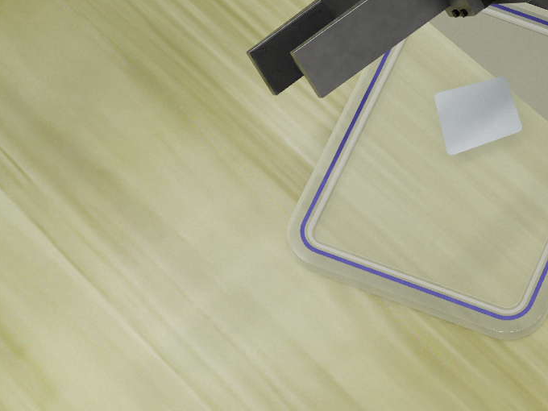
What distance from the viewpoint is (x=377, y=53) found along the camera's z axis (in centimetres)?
92.0

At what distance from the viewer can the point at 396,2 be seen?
92.0 cm

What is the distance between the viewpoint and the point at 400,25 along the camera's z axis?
3.026ft

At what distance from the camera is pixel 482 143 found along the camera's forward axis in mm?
1110

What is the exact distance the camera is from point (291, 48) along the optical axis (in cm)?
96.5

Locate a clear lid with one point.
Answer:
[509, 134]

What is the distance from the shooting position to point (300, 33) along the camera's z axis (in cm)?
96.6

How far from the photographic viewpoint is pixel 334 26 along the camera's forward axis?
91.2cm
